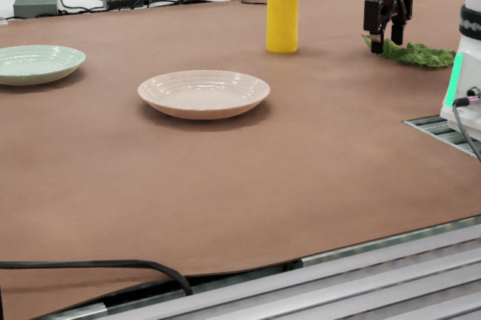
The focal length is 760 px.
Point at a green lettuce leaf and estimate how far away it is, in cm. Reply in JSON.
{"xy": [392, 53], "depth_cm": 140.3}
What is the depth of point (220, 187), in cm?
87.1
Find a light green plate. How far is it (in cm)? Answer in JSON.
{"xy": [3, 61], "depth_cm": 136.0}
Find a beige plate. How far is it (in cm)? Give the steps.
Location: (205, 95)
Edges: (138, 94), (268, 94)
Apparent size = 268 - 138 = 130 px
True size ~ 19.1 cm
Distance from the camera = focal length * true size / apparent size = 760 * 19.1 / 130 = 111.7 cm
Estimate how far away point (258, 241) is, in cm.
75.1
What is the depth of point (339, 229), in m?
0.774
